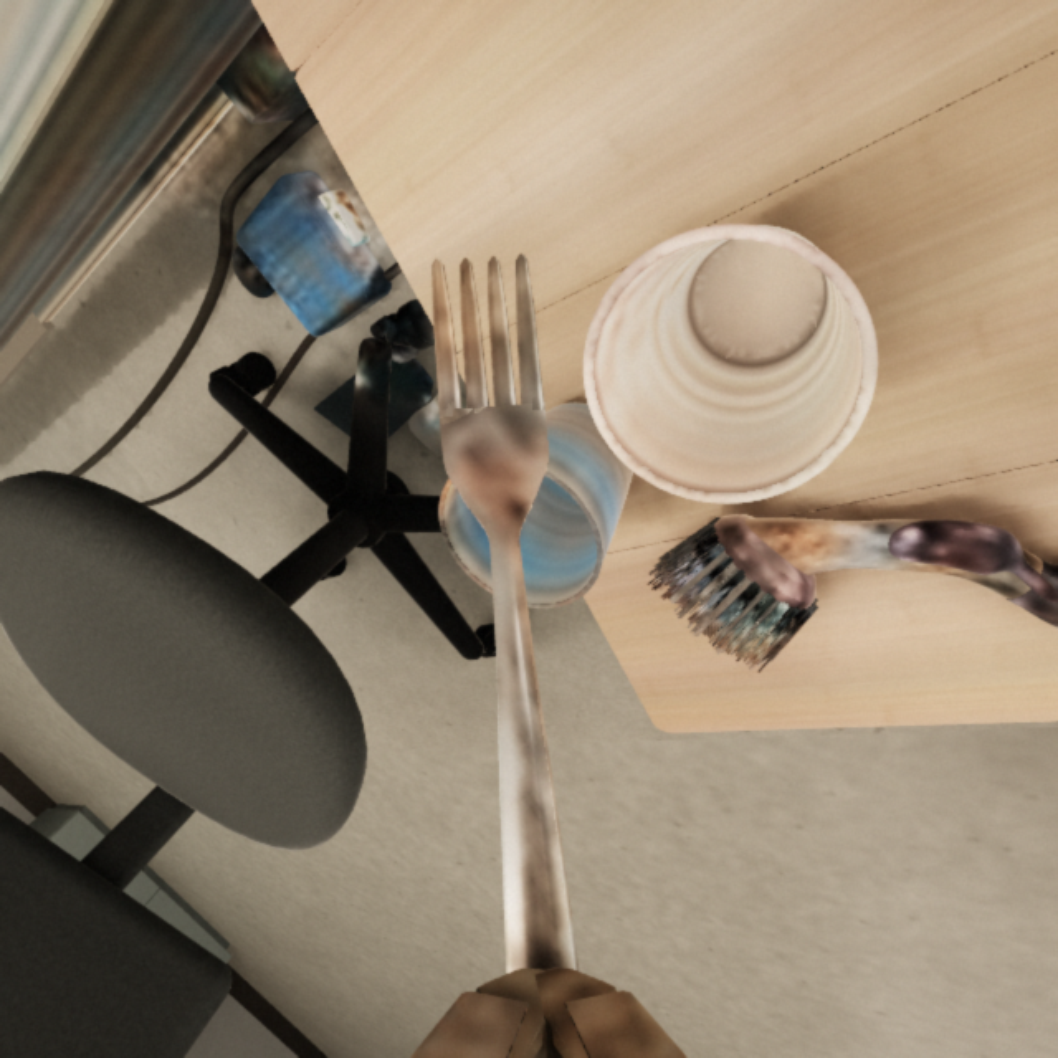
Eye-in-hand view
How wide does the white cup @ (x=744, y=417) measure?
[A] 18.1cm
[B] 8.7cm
[B]
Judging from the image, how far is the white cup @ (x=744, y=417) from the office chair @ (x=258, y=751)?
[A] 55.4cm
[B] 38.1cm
[A]
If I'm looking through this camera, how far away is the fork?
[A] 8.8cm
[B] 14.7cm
[B]
